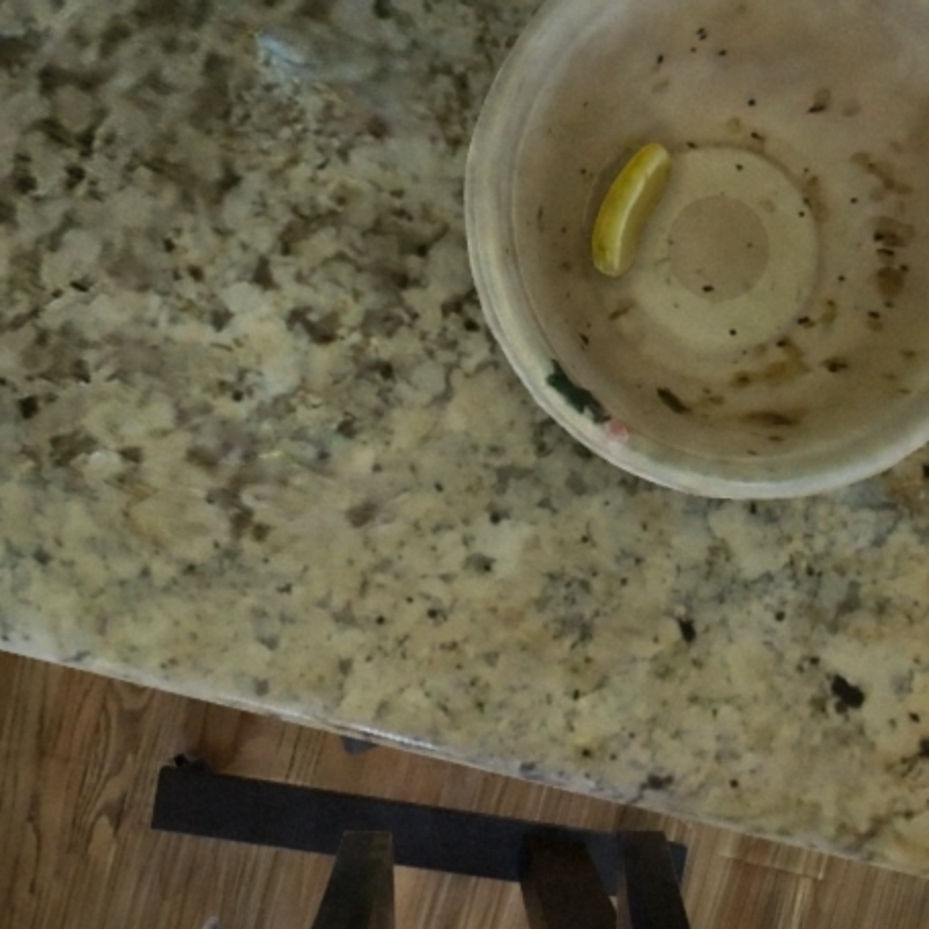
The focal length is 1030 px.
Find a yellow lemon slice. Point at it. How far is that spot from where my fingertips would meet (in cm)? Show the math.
Where the fingertips would meet: pixel (507, 886), depth ≈ 16.2 cm
Yellow lemon slice: pixel (619, 237), depth ≈ 40.1 cm
Ahead = object depth - fingertip depth = 40.1 - 16.2 = 23.9 cm
Right of the fingertips ≈ 4.1 cm
Down from the fingertips ≈ -18.4 cm
Distance = √(ahead² + right² + down²) = √(23.9² + 4.1² + (-18.4)²) = 30.4 cm
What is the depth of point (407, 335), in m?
0.426
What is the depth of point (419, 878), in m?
1.368
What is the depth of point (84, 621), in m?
0.423
